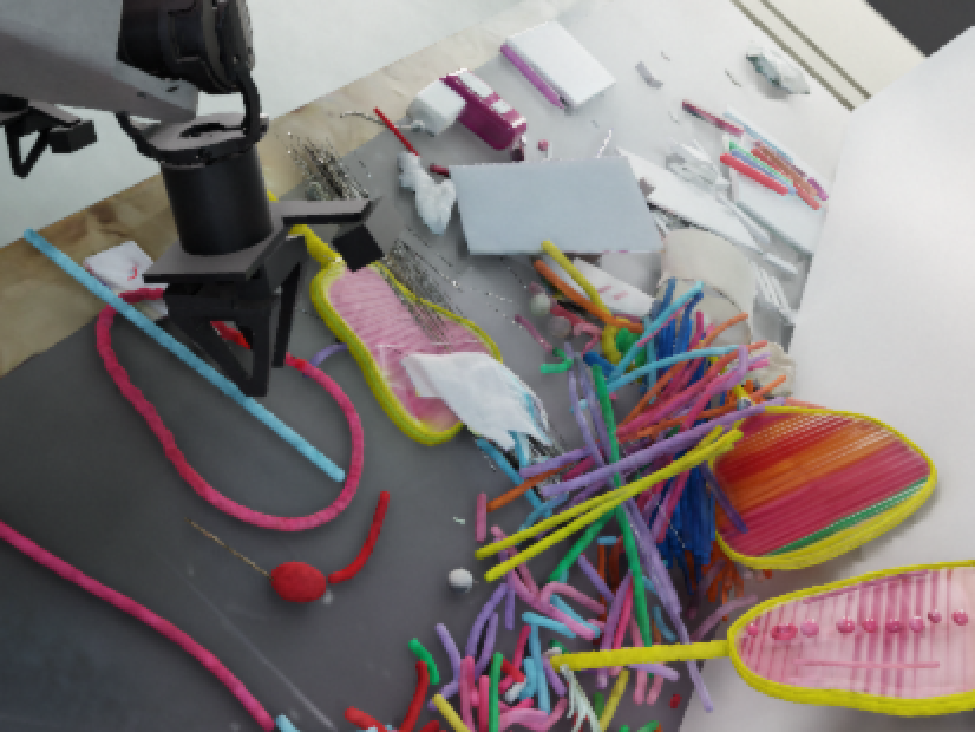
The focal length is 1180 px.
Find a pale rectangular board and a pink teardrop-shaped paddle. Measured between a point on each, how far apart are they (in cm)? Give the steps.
Pale rectangular board: pixel (548, 208), depth ≈ 109.1 cm
Pink teardrop-shaped paddle: pixel (865, 659), depth ≈ 67.5 cm
Offset across the image ≈ 33.9 cm
Depth offset = 109.1 - 67.5 = 41.6 cm
Total distance = √(offset across the image² + depth offset²) = √(33.9² + 41.6²) = 53.7 cm
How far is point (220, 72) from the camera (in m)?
0.626
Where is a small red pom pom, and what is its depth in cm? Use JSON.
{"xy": [300, 579], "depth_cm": 68.8}
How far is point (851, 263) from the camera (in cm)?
141.3
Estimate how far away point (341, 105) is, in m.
1.112
